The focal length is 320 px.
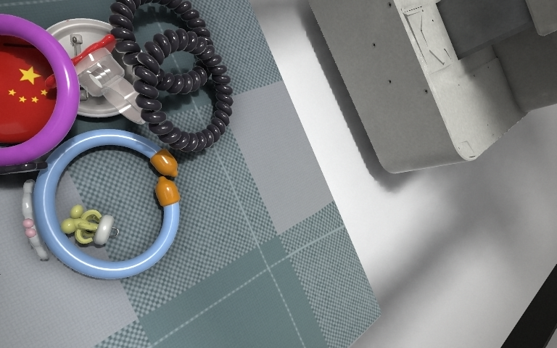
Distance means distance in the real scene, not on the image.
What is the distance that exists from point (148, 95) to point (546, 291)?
1466 millimetres

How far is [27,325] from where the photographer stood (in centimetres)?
11.6

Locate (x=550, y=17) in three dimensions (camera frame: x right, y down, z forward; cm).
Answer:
(42.7, -24.7, 50.0)

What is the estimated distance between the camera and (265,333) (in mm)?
160

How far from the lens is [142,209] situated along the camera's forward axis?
140 millimetres

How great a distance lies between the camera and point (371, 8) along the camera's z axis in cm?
60.8

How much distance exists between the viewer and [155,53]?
116 mm

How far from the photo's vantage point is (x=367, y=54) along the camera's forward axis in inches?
25.94

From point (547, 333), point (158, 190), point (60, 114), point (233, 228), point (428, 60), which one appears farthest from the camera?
point (547, 333)

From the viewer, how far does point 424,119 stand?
0.622 m

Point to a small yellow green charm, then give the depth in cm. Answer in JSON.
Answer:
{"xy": [104, 232], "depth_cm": 12.1}

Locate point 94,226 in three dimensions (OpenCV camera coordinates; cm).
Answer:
(-7.0, 2.0, 12.0)

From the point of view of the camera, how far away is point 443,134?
605 millimetres

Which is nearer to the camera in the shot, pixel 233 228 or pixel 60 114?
pixel 60 114

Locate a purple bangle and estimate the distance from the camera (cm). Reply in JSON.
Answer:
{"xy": [64, 109], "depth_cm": 10.7}

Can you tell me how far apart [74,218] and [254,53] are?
12.1 cm

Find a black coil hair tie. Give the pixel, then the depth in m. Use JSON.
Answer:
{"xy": [170, 42], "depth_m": 0.122}

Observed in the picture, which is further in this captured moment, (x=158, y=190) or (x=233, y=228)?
(x=233, y=228)

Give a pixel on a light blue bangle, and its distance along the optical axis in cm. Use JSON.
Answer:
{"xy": [35, 209], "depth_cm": 11.6}

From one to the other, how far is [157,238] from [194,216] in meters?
0.020

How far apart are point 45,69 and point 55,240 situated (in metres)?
0.064
